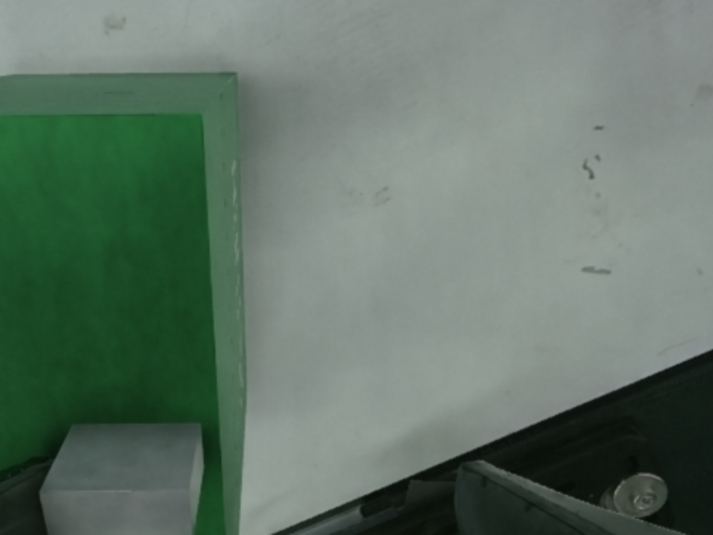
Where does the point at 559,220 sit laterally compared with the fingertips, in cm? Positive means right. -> +12.2
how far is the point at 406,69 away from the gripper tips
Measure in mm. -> 168
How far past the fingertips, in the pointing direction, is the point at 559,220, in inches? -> 5.6
